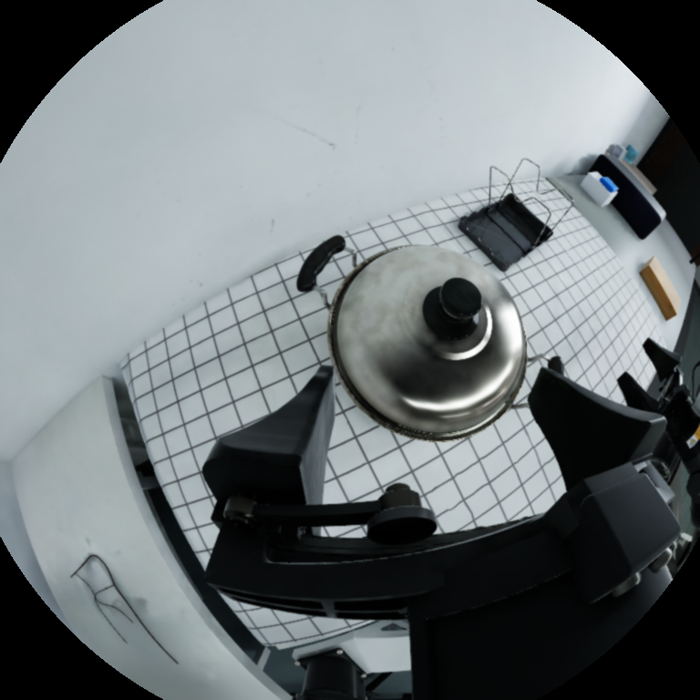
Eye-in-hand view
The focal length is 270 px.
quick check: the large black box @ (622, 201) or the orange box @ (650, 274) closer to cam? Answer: orange box
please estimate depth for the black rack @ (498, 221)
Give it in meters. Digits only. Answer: 0.493
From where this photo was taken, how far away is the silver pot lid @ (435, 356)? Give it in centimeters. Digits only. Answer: 22.3
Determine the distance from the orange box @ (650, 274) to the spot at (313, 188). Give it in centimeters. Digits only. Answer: 96.2
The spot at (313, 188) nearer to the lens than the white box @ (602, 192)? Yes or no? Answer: yes
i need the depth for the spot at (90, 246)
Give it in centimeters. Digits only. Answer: 20.6
